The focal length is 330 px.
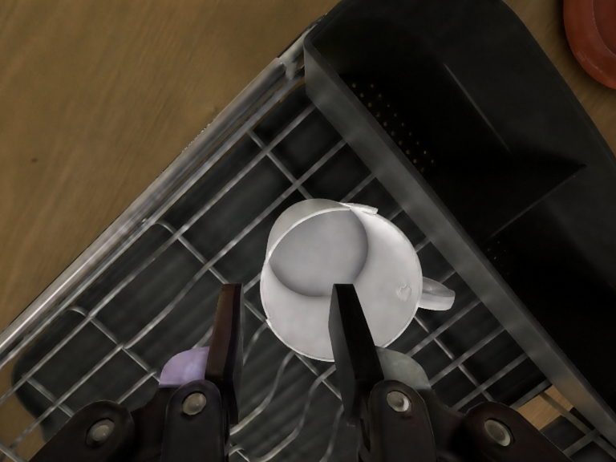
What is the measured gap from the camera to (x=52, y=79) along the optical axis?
0.23 metres

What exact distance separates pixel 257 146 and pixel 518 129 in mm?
146

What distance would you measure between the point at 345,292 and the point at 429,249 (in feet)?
0.54

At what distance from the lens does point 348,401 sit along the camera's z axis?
93 mm

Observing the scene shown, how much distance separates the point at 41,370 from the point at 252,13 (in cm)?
33.1

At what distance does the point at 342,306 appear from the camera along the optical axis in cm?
10.3

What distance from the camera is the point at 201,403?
0.07 meters

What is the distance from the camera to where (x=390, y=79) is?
7.75 inches

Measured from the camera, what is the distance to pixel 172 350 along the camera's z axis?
0.840ft

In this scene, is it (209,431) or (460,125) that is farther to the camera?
(460,125)

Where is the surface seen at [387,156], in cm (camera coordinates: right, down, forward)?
(3.1, -3.0, 13.9)

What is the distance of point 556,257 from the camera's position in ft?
0.68

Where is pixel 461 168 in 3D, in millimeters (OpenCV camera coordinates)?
(88, -37, 205)

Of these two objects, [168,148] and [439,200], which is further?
[168,148]

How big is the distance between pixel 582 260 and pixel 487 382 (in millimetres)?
130

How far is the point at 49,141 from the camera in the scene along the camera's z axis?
23.9cm

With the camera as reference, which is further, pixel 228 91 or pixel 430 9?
pixel 228 91
